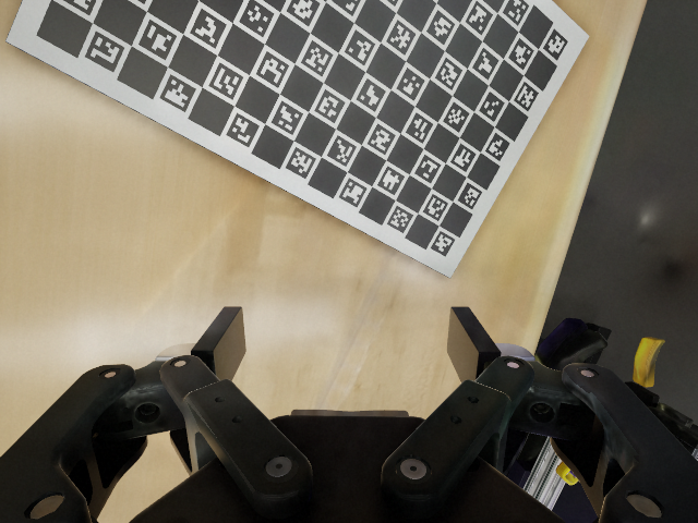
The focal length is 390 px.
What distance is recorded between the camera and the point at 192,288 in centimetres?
26.4

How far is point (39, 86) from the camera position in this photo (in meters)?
0.217

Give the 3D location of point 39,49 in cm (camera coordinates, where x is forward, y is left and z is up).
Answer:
(20.6, 16.2, 11.1)

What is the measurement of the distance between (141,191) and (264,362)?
0.143 metres

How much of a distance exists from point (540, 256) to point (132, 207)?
0.309m

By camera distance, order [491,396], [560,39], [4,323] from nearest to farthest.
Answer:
[491,396] < [4,323] < [560,39]

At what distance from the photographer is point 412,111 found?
0.263 meters

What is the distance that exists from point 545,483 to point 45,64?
0.563 meters

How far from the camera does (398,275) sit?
0.301 m

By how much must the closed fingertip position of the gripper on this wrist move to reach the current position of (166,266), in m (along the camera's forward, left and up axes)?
(0.082, 0.119, 0.021)

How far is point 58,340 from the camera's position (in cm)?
25.1

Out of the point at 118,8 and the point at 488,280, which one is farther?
the point at 488,280

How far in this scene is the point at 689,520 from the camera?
67 millimetres

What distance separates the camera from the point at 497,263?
32.1cm

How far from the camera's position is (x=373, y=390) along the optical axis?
321mm

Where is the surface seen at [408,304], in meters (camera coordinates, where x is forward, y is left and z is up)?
(0.309, -0.047, -0.034)

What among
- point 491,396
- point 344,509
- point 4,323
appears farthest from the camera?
point 4,323

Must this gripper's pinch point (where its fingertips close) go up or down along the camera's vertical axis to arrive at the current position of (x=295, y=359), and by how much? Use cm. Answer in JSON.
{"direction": "down", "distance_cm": 4.9}

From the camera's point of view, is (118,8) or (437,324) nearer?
(118,8)

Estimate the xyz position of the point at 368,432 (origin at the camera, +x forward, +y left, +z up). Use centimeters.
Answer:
(9.2, -0.4, -4.0)

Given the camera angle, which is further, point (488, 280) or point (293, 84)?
point (488, 280)

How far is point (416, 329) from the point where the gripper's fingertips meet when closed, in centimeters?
15.5

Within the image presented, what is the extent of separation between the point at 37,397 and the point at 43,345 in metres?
0.037

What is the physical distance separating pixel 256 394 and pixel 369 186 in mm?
175

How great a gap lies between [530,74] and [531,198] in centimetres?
9.1

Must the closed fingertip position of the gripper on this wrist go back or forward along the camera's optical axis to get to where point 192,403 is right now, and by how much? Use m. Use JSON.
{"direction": "back", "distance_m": 0.083}

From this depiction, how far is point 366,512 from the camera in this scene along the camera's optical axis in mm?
72
